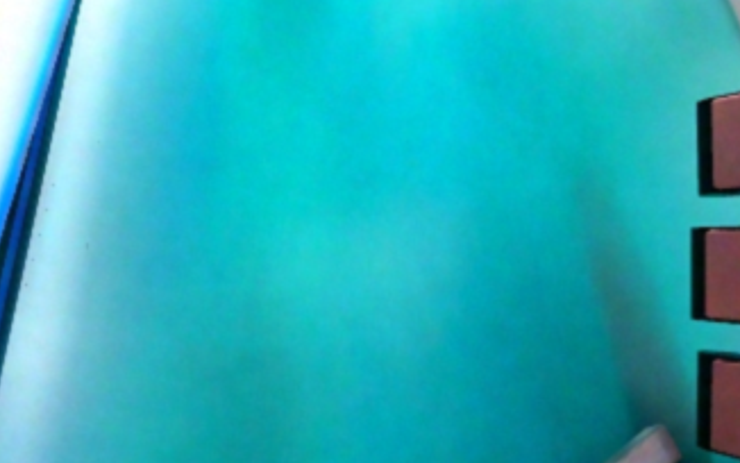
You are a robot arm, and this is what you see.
How far does the camera sit from pixel (350, 439) in millimetres?

125

Between pixel (486, 85) and pixel (180, 445), how far is it in millimetres?

149

Which object, pixel (180, 445) or pixel (600, 128), has more distance to the camera?

pixel (600, 128)

Please compute the straight-line distance between pixel (48, 332) and pixel (600, 128). Use millimetres.

204

Is pixel (185, 94) farther from the camera than pixel (48, 332), or is it the other way around?

pixel (185, 94)

Find the distance between pixel (486, 85) and the camera. Use millimetres.

207

How long would a straight line from pixel (66, 221) to pixel (185, 94) be in millimetres?

41

